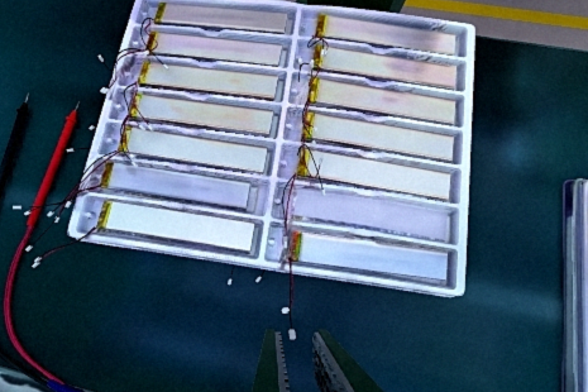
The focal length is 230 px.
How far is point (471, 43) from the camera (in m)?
0.207
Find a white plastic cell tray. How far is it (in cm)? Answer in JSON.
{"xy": [268, 252], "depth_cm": 18.8}
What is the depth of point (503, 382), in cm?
18.2
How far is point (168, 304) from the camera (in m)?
0.202
